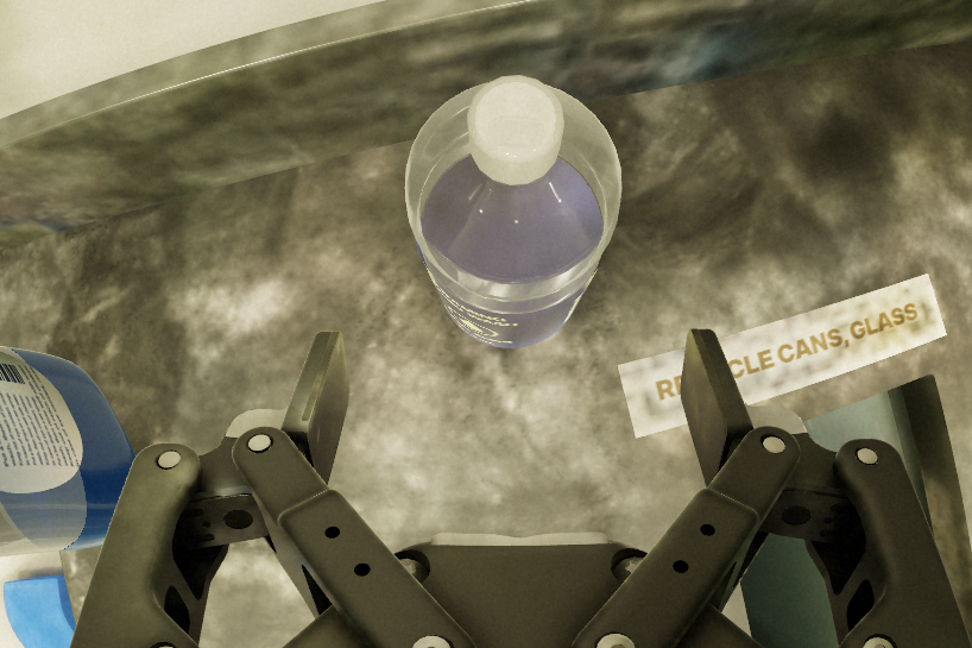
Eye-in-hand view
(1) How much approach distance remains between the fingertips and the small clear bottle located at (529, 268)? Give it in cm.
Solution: 1.0 cm forward.
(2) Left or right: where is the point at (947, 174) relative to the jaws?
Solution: It's right for the point at (947, 174).
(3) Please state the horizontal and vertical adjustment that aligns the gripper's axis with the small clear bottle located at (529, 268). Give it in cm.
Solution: It's 0.4 cm right and 1.4 cm up.
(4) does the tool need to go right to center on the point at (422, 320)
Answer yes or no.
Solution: no
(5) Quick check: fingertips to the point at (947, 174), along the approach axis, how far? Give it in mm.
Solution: Approximately 176 mm.
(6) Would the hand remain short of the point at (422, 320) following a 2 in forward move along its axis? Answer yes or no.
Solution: yes
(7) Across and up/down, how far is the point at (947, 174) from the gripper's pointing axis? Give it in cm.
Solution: Move the gripper 25.7 cm right and 2.1 cm down.
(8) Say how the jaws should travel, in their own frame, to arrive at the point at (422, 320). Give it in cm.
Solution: The TCP reaches the point at (422, 320) after a tool-frame translation of 4.2 cm left, 7.9 cm down and 12.1 cm forward.
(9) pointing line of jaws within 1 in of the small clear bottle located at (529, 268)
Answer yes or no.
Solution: yes
